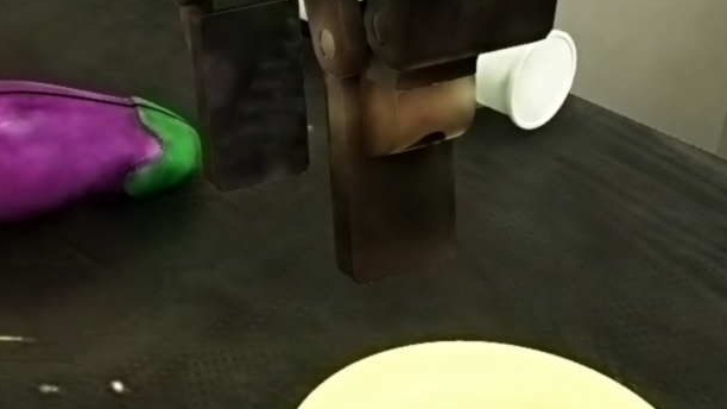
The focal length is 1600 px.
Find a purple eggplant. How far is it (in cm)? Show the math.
Location: (102, 142)
Opposite edges: (61, 87), (61, 205)
Apparent size = 205 − 87 = 118 px
Real size ≈ 3.2 cm
Depth = focal length × real size ÷ apparent size = 1600 × 3.2 ÷ 118 = 43.4 cm
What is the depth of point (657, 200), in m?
0.462
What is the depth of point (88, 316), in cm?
41.0
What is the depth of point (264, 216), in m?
0.449
